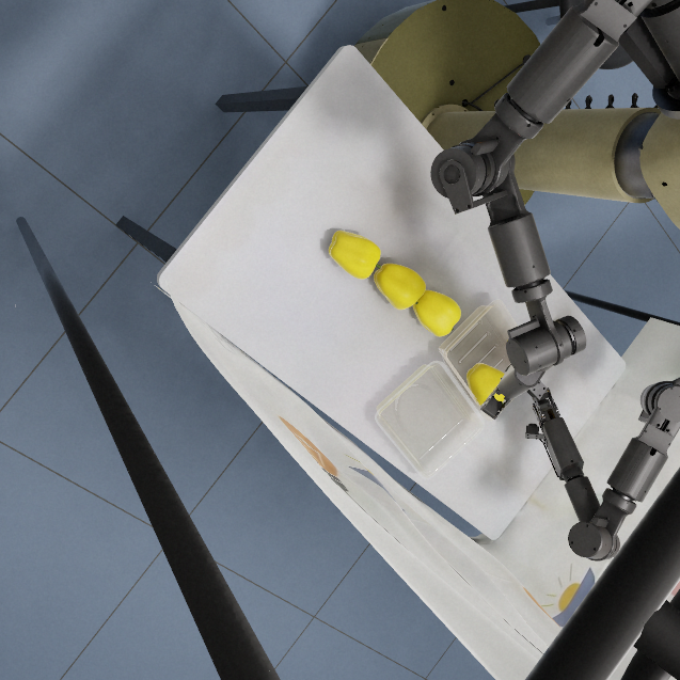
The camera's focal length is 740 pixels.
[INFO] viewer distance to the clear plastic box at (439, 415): 1.47 m
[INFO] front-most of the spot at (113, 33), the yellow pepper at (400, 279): the yellow pepper at (400, 279)
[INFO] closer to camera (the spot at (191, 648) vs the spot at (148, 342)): the spot at (148, 342)
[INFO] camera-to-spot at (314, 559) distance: 2.36 m
